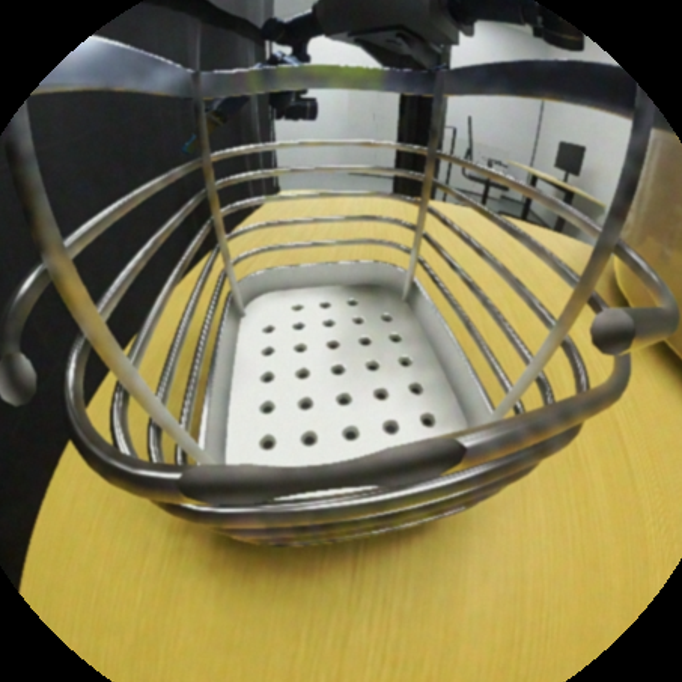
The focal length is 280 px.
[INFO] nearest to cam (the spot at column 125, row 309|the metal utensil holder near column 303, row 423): the metal utensil holder near column 303, row 423
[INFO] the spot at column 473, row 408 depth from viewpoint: 2.8 inches
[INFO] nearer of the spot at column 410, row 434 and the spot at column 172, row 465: the spot at column 172, row 465
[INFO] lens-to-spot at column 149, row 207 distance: 20.7 inches
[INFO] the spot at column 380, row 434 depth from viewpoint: 2.8 inches
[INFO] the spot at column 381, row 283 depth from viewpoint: 4.8 inches
